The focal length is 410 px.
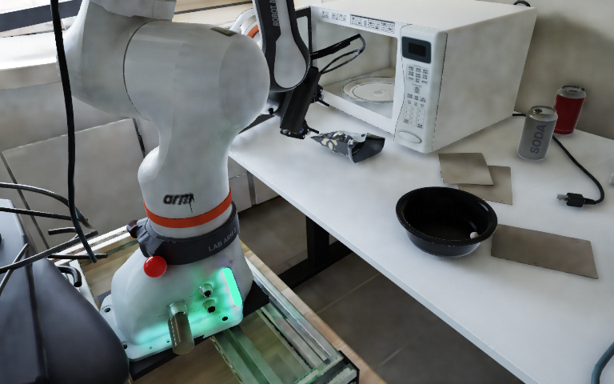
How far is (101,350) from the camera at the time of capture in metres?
0.514

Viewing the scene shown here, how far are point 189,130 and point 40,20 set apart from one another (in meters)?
0.458

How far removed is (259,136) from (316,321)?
2.251 feet

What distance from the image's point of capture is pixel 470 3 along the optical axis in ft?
3.761

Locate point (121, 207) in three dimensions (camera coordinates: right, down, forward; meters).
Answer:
(-0.759, 0.064, 1.692)

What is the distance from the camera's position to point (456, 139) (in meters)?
1.091

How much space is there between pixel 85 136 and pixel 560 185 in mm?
1493

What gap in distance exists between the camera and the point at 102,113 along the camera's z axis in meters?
1.505

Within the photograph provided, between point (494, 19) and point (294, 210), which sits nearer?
point (494, 19)

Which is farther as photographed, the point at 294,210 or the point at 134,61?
the point at 294,210

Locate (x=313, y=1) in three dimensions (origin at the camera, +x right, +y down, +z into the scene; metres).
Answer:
(0.030, -0.834, 1.805)

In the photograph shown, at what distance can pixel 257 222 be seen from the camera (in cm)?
209.5

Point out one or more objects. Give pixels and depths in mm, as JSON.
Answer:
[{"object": "silver can", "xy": [537, 133], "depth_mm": 969}, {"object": "flat brown card", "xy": [472, 171], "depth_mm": 970}, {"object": "black bowl", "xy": [454, 222], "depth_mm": 816}, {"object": "glass turntable", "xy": [359, 86], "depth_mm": 1323}, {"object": "red can", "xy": [568, 108], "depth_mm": 1072}]

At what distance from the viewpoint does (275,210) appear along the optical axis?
7.158ft

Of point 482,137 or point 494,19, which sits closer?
point 494,19

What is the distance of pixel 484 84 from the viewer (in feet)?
3.469

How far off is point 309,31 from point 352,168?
0.517m

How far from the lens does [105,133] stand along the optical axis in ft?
5.016
